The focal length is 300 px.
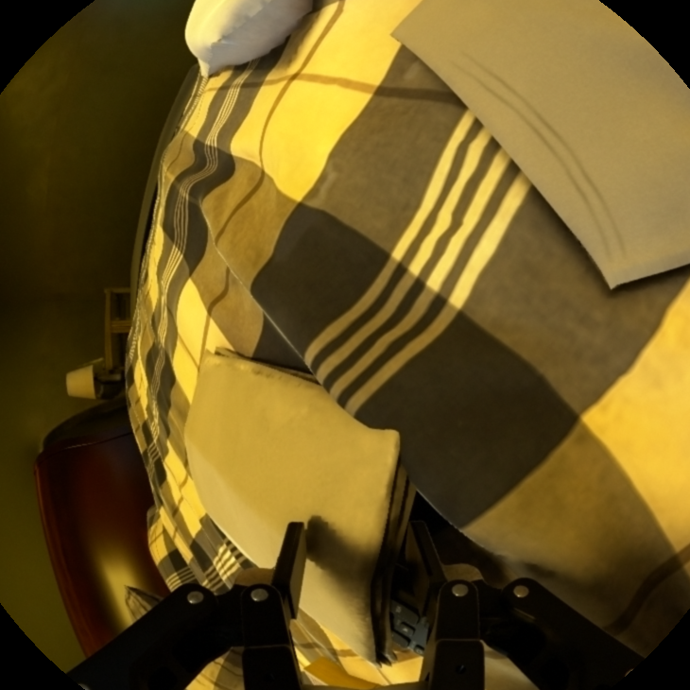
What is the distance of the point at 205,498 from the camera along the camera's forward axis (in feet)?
0.66

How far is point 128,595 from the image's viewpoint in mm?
289

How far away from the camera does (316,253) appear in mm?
145

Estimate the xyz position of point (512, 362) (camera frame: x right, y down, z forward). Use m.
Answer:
(0.056, 0.006, 0.088)

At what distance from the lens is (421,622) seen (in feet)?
0.28

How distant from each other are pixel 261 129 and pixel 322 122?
0.07 meters

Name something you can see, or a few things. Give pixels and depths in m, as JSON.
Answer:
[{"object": "small folded gray cloth", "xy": [250, 445], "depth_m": 0.152}, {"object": "lamp", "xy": [79, 381], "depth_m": 1.277}]

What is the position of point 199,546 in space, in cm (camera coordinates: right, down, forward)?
(-27.5, 37.9, 42.1)

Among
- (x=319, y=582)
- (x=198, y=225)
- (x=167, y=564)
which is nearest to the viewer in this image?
(x=319, y=582)

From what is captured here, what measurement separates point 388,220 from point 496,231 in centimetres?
5.2

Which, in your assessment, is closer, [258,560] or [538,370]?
[538,370]

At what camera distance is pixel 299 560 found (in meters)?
0.09

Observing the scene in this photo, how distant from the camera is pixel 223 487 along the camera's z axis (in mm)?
164

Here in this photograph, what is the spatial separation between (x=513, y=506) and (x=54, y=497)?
5.597 ft

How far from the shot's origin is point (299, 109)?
144 mm

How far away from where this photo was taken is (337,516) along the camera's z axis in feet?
0.34

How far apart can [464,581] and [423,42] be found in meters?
0.18
